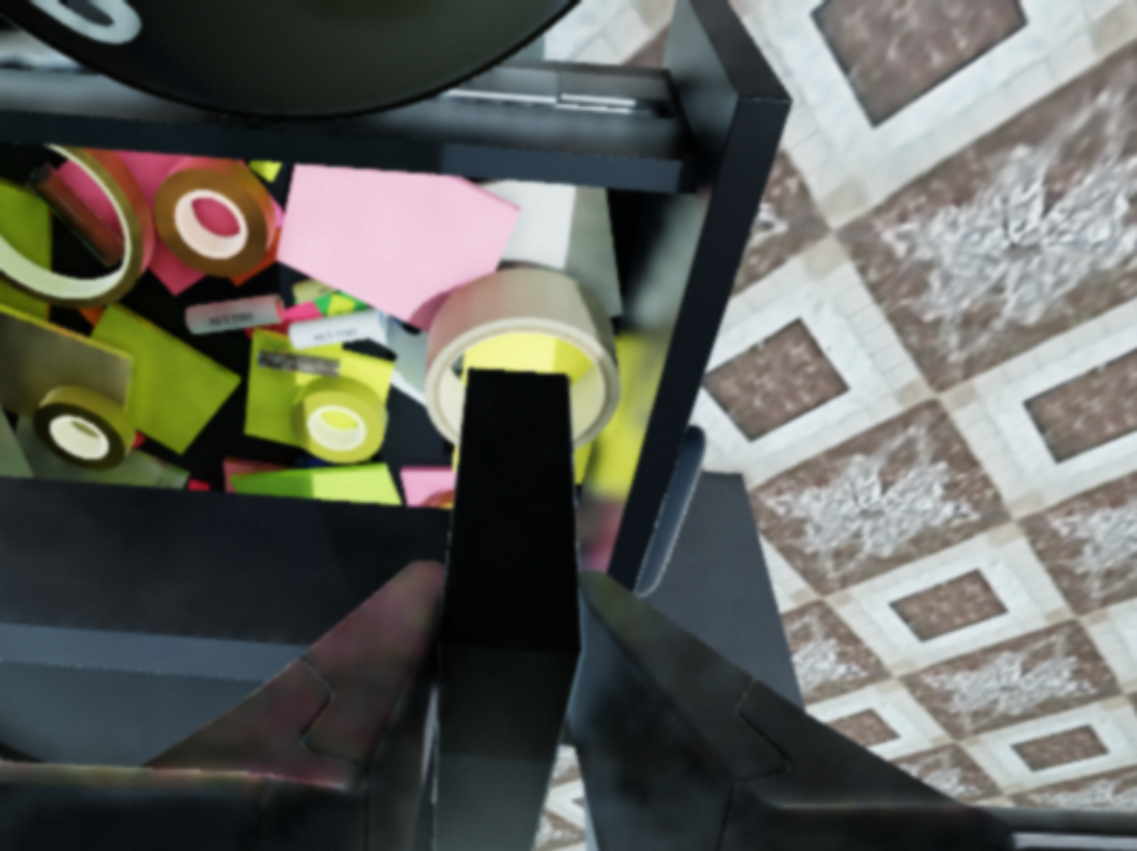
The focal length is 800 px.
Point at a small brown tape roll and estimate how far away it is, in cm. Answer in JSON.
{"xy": [253, 209], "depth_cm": 35.9}
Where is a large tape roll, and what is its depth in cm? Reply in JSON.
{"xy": [90, 159], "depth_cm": 34.9}
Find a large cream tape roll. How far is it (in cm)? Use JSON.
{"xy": [568, 301], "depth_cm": 35.0}
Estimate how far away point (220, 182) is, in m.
0.351
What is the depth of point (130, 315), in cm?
41.8
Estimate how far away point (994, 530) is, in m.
0.777
